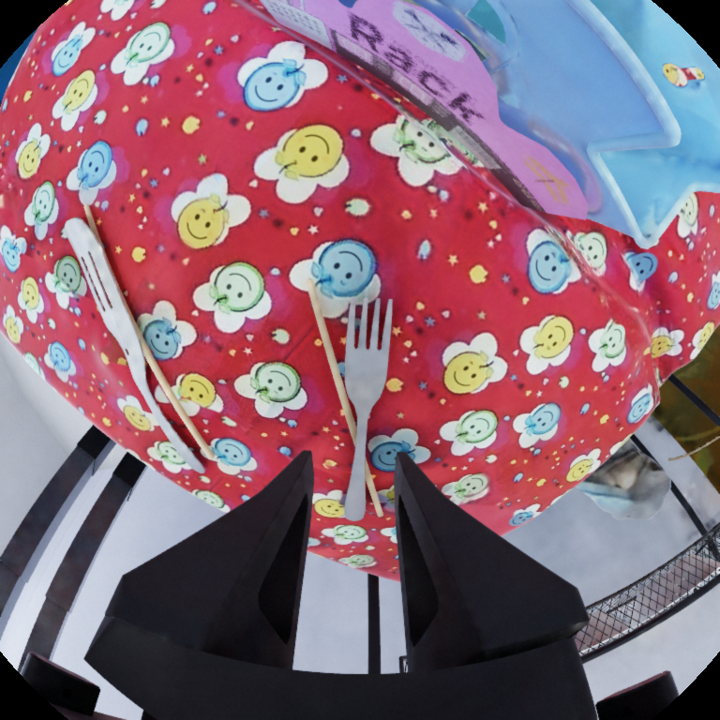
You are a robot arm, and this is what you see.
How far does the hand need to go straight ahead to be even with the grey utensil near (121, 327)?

6.5 centimeters

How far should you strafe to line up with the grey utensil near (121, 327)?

left by 14.1 centimeters

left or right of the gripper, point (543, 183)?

right

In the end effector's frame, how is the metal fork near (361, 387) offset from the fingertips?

right by 0.2 centimeters, then down by 1.0 centimeters, then forward by 7.2 centimeters

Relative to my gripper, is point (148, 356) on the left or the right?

left

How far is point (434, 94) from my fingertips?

14.3 centimeters

